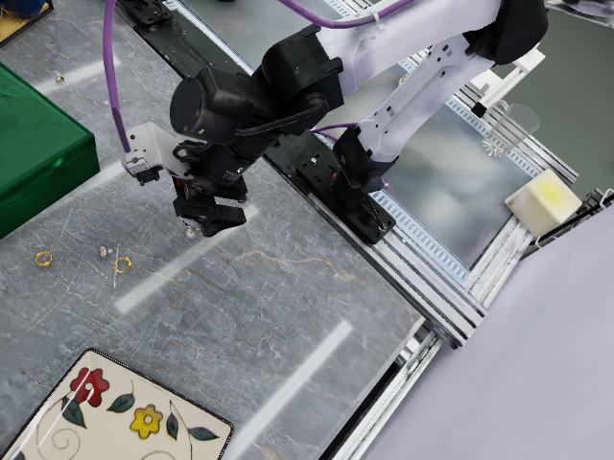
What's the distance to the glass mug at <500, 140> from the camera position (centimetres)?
91.6
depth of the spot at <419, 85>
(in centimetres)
55.1
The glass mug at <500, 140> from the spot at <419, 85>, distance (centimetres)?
45.3
